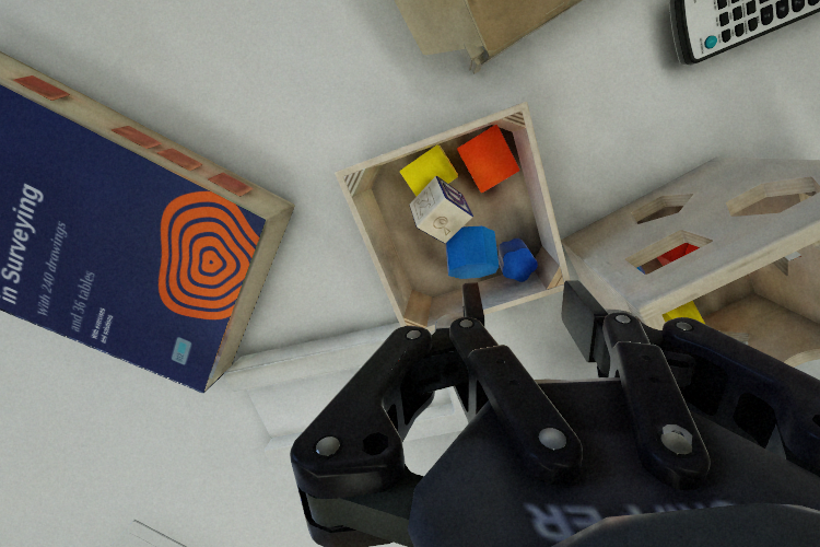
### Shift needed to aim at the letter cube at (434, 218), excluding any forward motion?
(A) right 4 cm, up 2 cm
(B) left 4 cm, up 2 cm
(B) left 4 cm, up 2 cm

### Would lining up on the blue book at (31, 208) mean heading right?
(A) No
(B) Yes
(A) No

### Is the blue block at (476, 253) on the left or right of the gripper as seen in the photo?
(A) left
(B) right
(A) left

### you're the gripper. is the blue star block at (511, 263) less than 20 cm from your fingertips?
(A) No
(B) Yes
(B) Yes

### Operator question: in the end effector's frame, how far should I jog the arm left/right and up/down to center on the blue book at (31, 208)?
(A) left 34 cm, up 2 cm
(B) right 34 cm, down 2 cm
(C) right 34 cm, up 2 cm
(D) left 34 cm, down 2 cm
(A) left 34 cm, up 2 cm

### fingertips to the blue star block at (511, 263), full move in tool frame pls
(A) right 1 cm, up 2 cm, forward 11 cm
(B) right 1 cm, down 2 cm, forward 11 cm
(B) right 1 cm, down 2 cm, forward 11 cm

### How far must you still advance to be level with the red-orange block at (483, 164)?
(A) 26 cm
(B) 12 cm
(B) 12 cm

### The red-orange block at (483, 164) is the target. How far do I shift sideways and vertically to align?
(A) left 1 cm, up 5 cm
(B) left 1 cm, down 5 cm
(A) left 1 cm, up 5 cm

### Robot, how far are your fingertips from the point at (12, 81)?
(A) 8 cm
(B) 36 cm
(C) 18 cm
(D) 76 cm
(B) 36 cm

